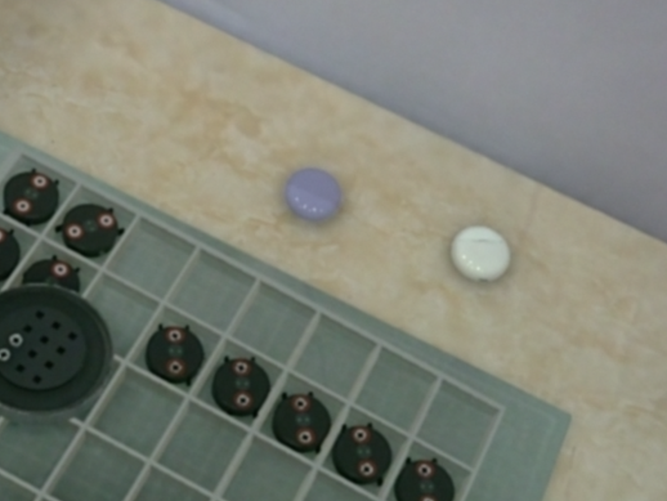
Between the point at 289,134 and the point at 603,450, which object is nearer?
the point at 603,450

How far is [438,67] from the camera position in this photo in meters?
1.25

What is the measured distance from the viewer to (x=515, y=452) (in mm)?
1121

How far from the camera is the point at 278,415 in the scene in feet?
3.51

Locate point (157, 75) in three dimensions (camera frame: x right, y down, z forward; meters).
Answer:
(-0.155, -0.154, 1.239)

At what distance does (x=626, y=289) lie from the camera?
4.058ft

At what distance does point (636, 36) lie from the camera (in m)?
1.14

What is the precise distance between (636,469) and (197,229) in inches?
16.05

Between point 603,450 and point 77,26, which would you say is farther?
point 77,26

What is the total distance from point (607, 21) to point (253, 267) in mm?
345

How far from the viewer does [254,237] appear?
1173mm

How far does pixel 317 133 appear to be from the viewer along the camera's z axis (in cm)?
124.7

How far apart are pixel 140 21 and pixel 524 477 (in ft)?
1.73

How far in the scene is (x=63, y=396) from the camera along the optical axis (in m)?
1.02

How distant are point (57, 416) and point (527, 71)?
0.50 metres

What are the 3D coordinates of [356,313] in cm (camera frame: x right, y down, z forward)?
(1.8, 5.2, 115.4)
